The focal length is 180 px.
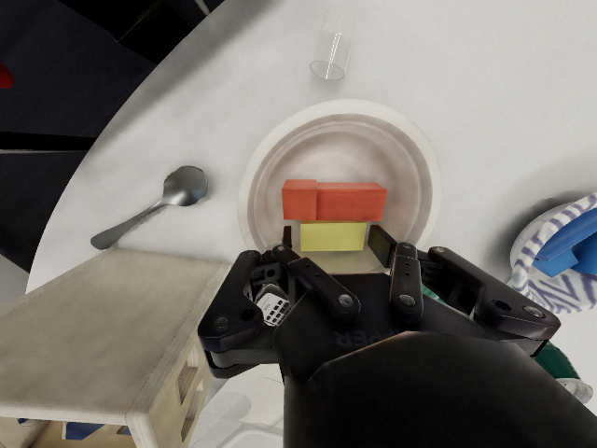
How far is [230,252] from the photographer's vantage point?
22.2cm

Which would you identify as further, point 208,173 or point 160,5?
point 160,5

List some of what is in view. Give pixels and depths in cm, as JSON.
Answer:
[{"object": "yellow block", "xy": [344, 237], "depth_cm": 16.8}, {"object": "red block", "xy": [333, 205], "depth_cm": 16.1}, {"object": "red cube", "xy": [293, 201], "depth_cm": 15.6}, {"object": "silver spoon", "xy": [178, 190], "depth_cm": 18.9}, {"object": "clear cylinder", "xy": [341, 32], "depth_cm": 12.3}]

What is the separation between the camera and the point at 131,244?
21.6 cm

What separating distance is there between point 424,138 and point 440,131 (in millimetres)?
80

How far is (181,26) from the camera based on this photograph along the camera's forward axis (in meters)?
0.247

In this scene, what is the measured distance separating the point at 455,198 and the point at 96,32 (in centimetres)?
128.5

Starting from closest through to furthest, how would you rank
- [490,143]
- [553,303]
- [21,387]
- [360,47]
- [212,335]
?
[212,335], [21,387], [360,47], [490,143], [553,303]

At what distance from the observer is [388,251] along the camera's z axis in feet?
0.437

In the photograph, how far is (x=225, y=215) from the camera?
0.203 m

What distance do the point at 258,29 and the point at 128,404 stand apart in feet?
0.863

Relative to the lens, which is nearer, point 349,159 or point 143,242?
point 349,159

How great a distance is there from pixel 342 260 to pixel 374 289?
105 mm

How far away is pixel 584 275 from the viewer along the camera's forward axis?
0.218m

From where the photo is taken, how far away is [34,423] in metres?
0.160

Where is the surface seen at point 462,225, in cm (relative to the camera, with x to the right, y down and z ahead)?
(19.0, 0.2, 21.0)

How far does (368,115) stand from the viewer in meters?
0.113

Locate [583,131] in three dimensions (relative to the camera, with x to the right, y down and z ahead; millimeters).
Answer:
(270, -88, 172)
